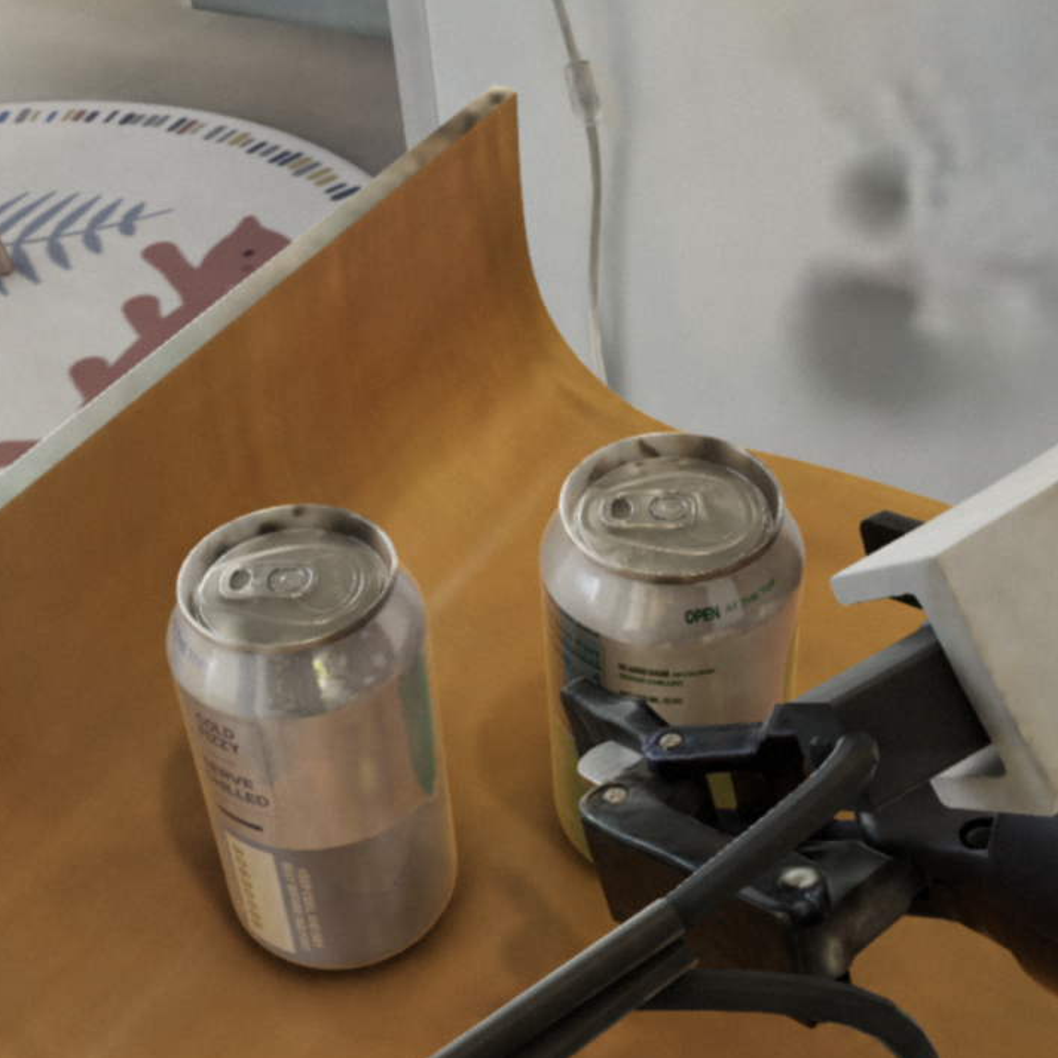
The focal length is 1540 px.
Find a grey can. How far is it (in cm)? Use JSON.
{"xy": [323, 712], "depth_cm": 36.0}
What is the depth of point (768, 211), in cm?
86.8
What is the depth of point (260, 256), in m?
1.872
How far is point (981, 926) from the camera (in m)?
0.269
